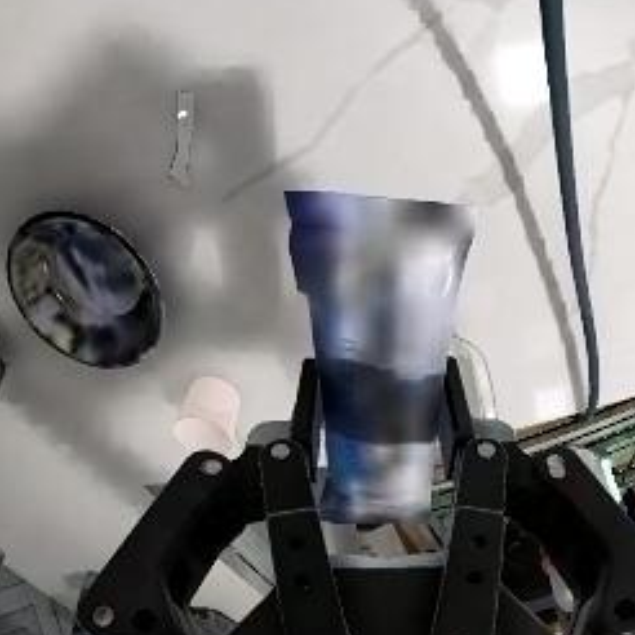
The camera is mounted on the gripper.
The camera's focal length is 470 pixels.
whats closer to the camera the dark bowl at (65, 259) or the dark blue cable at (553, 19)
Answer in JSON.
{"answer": "dark blue cable"}
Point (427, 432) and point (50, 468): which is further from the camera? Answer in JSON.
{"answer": "point (50, 468)"}
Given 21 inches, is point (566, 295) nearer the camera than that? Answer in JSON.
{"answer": true}
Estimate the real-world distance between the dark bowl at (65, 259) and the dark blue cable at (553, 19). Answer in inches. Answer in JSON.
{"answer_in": 13.4}
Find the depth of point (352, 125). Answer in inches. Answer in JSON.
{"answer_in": 10.0}
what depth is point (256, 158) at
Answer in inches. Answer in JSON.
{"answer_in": 10.7}
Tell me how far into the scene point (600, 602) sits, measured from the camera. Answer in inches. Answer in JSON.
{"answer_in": 3.0}
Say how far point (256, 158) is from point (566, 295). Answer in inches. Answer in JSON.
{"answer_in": 9.3}
